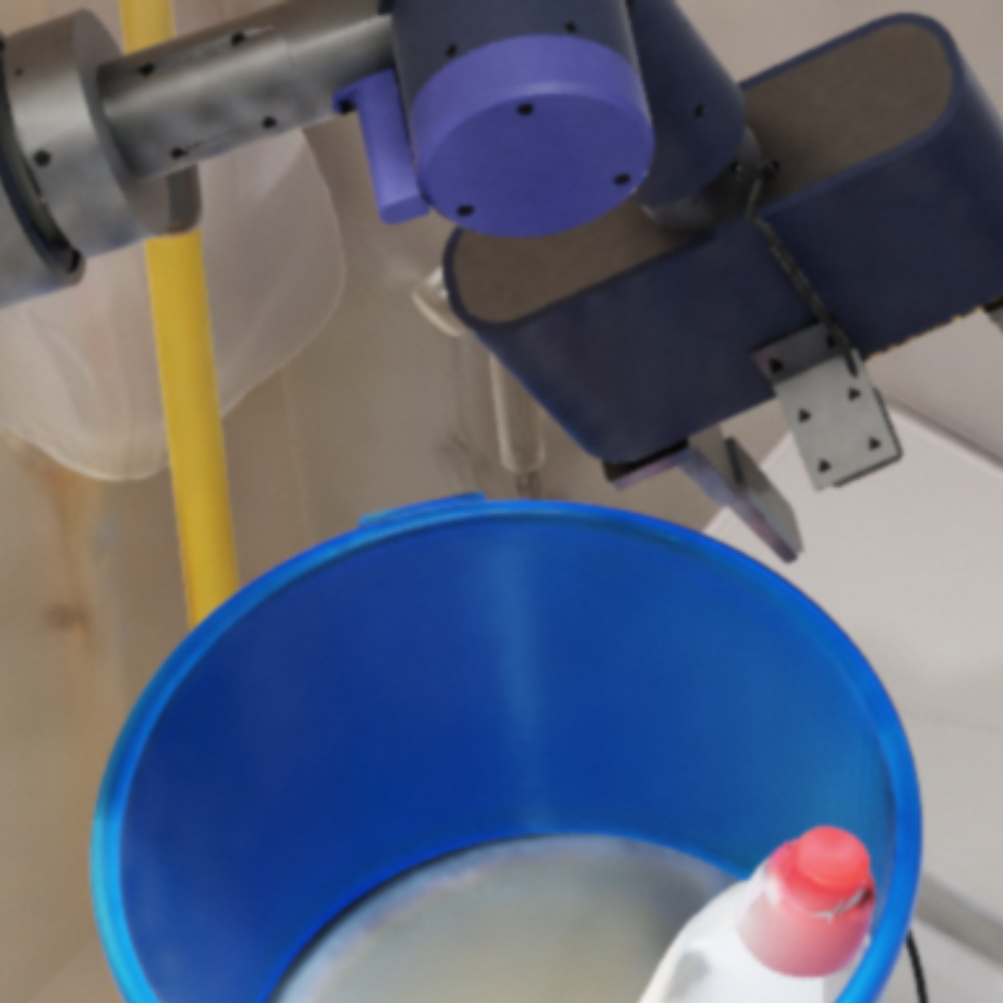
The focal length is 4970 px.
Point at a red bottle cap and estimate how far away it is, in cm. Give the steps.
Location: (832, 858)
Opposite edges: (759, 867), (864, 938)
Size in pixels = √((864 − 759)² + (938 − 867)²) = 127 px
Physical size ≈ 4.0 cm
Depth = focal length × physical size ÷ size in pixels = 4970 × 4.0 ÷ 127 = 156.5 cm
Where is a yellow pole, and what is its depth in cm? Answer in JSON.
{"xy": [186, 347], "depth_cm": 192.3}
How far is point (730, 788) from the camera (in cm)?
173.1
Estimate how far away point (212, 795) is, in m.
1.66
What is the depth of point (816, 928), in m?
1.55
